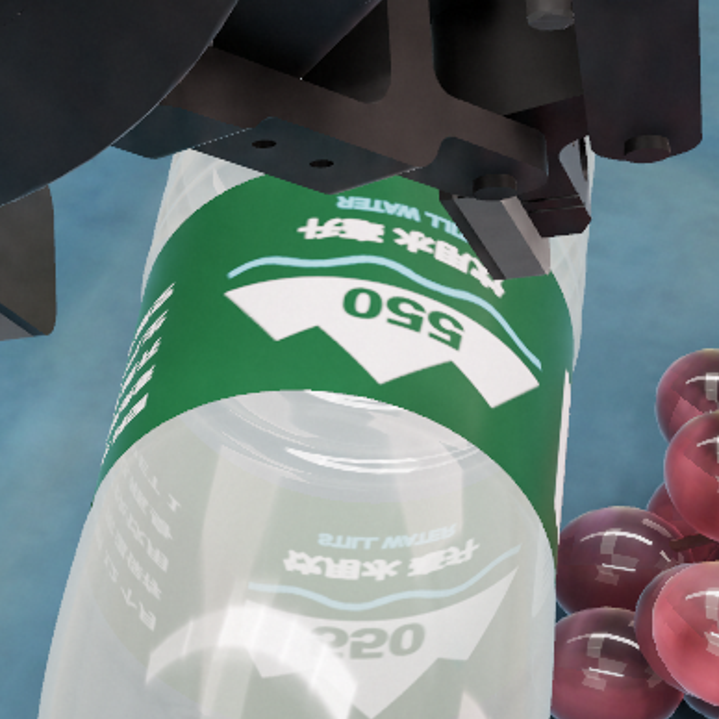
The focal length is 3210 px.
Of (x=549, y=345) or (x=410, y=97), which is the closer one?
(x=410, y=97)

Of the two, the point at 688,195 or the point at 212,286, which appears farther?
the point at 688,195

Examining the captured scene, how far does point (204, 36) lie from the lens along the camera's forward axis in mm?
275

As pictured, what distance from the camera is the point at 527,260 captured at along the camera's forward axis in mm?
387

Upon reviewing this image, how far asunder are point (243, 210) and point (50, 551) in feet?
0.270

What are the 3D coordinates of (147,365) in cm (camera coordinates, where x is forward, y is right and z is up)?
(43.3, -2.9, -0.1)

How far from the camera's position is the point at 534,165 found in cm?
35.0

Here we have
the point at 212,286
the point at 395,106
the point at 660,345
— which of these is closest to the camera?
the point at 395,106

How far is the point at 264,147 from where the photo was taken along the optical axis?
32.5cm

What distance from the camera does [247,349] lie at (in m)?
0.418

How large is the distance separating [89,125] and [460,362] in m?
0.156

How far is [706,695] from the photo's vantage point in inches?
17.45

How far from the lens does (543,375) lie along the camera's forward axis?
43.8 cm

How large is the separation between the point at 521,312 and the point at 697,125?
10.3cm

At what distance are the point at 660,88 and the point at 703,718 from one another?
17.1 centimetres

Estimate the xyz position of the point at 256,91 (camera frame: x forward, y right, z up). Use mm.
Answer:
(315, -10, 26)

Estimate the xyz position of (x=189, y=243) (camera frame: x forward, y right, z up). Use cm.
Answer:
(44.9, -2.4, 1.6)

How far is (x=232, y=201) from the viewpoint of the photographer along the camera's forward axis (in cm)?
44.9

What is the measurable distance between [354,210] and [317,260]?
0.012 m

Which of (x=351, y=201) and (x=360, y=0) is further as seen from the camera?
(x=351, y=201)

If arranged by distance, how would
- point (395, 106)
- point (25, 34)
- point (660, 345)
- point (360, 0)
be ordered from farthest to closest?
point (660, 345)
point (395, 106)
point (360, 0)
point (25, 34)

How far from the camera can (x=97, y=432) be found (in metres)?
0.523

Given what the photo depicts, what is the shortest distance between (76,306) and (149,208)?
0.030m
